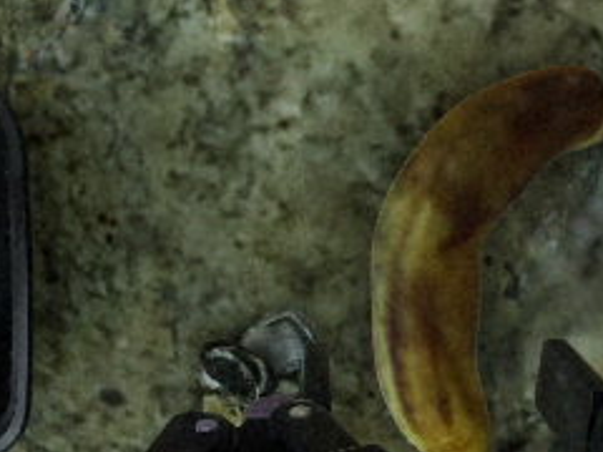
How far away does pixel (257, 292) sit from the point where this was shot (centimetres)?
about 23.3 centimetres

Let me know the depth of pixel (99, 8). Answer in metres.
about 0.217 metres

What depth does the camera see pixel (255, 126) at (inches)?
about 8.8 inches

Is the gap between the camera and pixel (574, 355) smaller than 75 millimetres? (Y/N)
N

